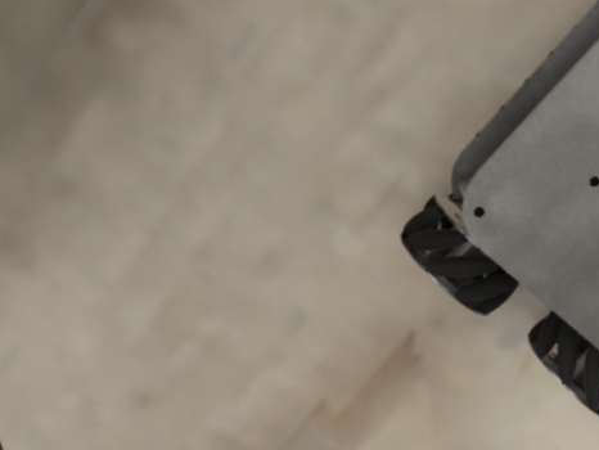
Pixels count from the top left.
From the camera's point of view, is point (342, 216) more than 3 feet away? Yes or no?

yes

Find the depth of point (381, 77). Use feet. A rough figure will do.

4 feet from the camera.

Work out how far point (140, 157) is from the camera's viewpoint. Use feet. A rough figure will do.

Roughly 4 feet from the viewpoint.

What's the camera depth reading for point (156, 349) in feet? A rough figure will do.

It's roughly 5 feet from the lens.

